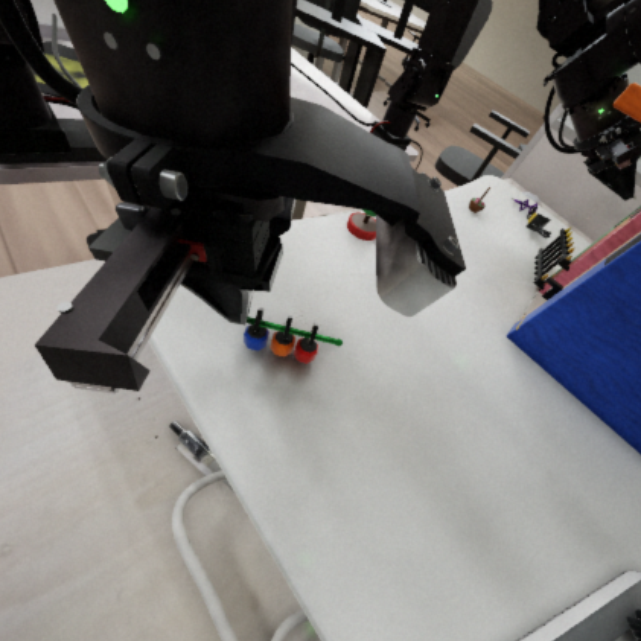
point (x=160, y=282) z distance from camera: 8 centimeters
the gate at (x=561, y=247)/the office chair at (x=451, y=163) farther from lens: the office chair
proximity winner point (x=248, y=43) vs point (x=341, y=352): point (x=248, y=43)
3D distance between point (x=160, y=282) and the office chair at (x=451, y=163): 189 centimeters
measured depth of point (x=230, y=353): 20 centimeters
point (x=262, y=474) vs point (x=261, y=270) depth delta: 5 centimeters
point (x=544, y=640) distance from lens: 13 centimeters
